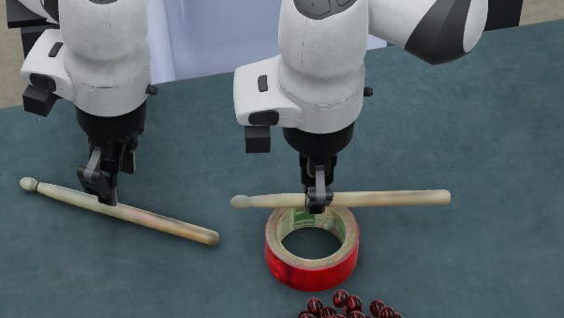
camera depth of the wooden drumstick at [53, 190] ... 2.03 m.
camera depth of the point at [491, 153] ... 2.09 m.
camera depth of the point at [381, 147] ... 2.09 m.
